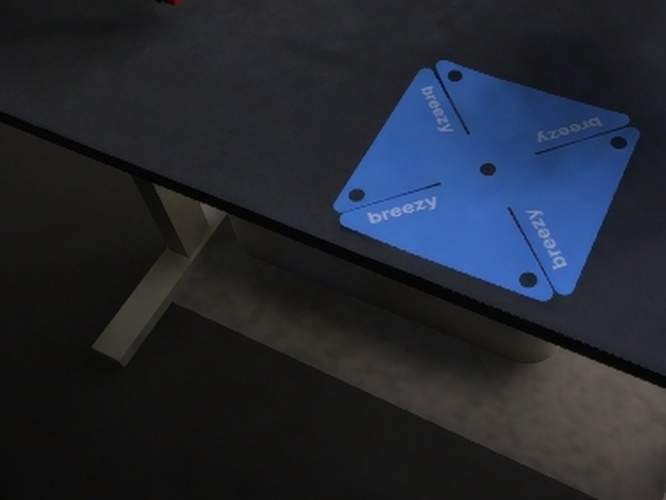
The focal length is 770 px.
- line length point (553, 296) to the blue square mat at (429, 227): 11.5 cm
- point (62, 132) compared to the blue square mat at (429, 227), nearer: The blue square mat at (429, 227)
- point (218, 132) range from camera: 72.0 cm
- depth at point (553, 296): 58.7 cm
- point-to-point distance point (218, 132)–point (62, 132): 15.2 cm
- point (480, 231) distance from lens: 62.7 cm
